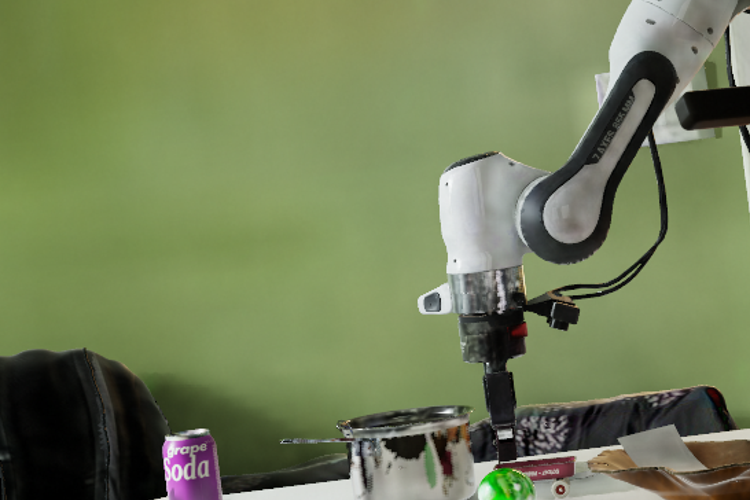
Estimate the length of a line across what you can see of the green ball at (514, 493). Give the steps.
Physical size ≈ 6.6 cm
Edges: (478, 493), (535, 493)
Apparent size = 535 - 478 = 57 px
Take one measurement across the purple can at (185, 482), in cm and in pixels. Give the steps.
Physical size ≈ 6.6 cm
Edges: (166, 485), (219, 479)
Apparent size = √((219 - 166)² + (485 - 479)²) = 53 px
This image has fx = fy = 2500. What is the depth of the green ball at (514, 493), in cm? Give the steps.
Distance from the camera = focal length × physical size / apparent size = 2500 × 6.6 / 57 = 289.5 cm
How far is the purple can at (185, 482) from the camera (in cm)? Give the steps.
Distance from the camera = focal length × physical size / apparent size = 2500 × 6.6 / 53 = 311.3 cm
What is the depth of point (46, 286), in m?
3.96
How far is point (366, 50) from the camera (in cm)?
394.7
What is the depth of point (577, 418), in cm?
379.7
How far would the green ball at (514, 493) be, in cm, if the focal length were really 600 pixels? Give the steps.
Distance from the camera = focal length × physical size / apparent size = 600 × 6.6 / 57 = 69.5 cm
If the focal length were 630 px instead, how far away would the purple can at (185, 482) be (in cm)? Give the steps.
Distance from the camera = focal length × physical size / apparent size = 630 × 6.6 / 53 = 78.5 cm
